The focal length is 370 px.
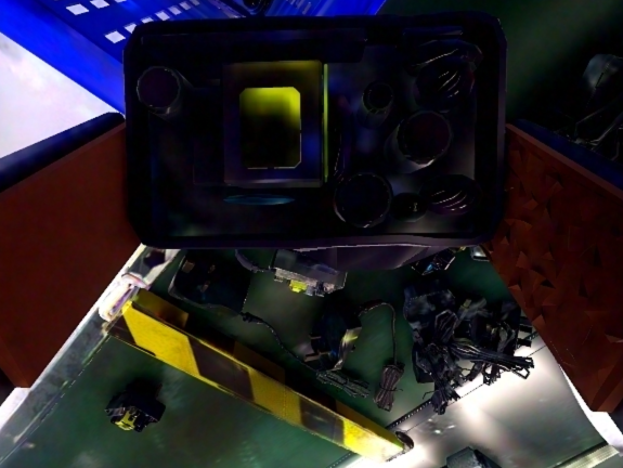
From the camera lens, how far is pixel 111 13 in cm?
17.6

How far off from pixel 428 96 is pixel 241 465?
66.6cm

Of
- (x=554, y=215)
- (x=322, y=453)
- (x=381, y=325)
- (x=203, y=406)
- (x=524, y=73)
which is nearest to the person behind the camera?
(x=554, y=215)

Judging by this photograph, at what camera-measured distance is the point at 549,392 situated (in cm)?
53.8

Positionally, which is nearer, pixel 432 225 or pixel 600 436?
pixel 432 225

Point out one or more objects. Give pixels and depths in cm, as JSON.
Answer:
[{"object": "dark bundled cable", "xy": [362, 386], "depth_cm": 48.2}, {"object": "tangled black cables", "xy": [442, 379], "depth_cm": 42.4}, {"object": "yellow black striped barrier", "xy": [204, 362], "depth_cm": 42.1}, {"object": "black electronic module", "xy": [207, 275], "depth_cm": 36.9}]

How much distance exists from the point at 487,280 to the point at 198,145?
0.43m

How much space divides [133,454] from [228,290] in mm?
381

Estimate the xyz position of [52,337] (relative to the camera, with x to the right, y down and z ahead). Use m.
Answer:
(-0.038, 0.015, 0.054)

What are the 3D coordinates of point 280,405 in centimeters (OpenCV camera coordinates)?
(-4.0, 21.7, 47.1)

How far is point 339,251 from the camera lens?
83 mm

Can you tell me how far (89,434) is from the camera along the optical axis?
20.76 inches

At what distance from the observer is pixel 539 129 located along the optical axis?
0.07 m

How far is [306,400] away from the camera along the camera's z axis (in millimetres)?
469

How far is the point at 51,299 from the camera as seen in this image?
53 millimetres

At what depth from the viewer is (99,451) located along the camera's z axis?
0.55m

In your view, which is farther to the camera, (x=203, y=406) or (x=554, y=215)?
(x=203, y=406)

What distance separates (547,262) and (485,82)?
0.04m
